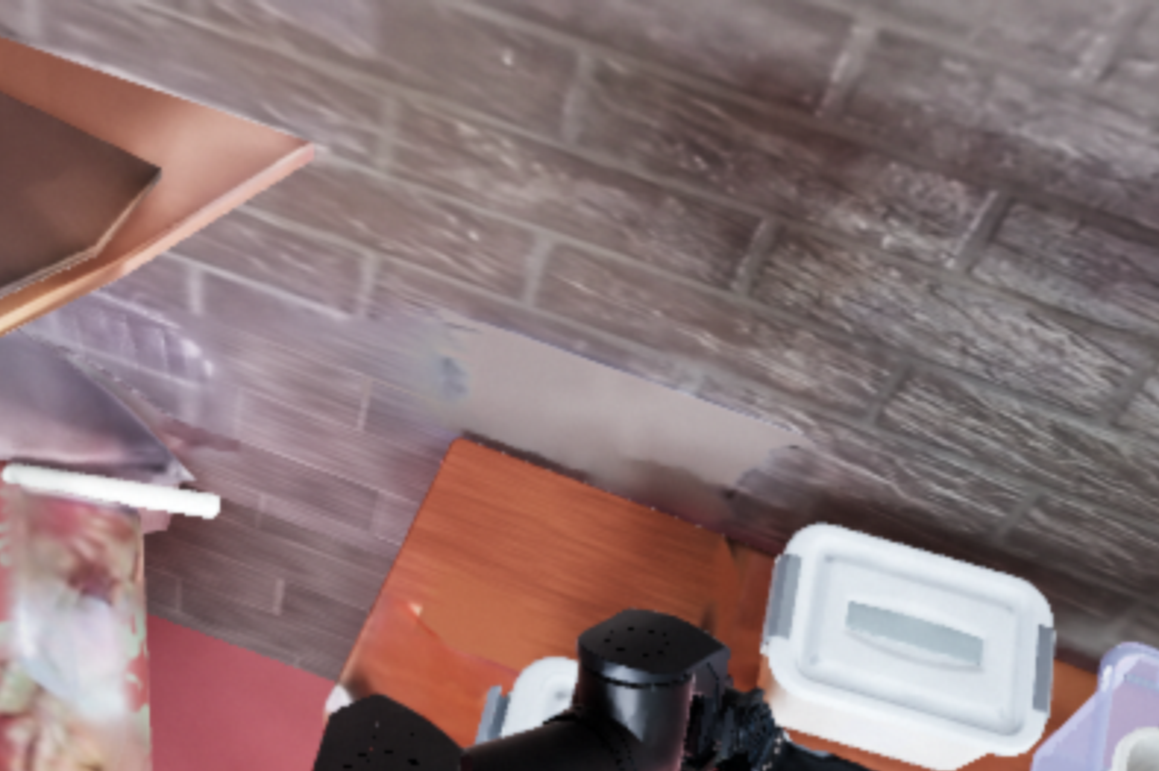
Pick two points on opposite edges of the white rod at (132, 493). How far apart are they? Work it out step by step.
Physical size ≈ 22.5 cm
Endpoints: (3, 473), (219, 507)
Size in pixels = √((219 − 3)² + (507 − 473)²) = 219 px
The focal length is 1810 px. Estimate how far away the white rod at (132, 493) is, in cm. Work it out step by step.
Distance from the camera = focal length × physical size ÷ size in pixels = 1810 × 22.5 ÷ 219 = 186.0 cm
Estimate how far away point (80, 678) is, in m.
1.768
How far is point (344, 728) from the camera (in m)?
1.019
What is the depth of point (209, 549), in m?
2.214
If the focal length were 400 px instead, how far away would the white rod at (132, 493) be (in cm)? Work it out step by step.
Distance from the camera = focal length × physical size ÷ size in pixels = 400 × 22.5 ÷ 219 = 41.1 cm
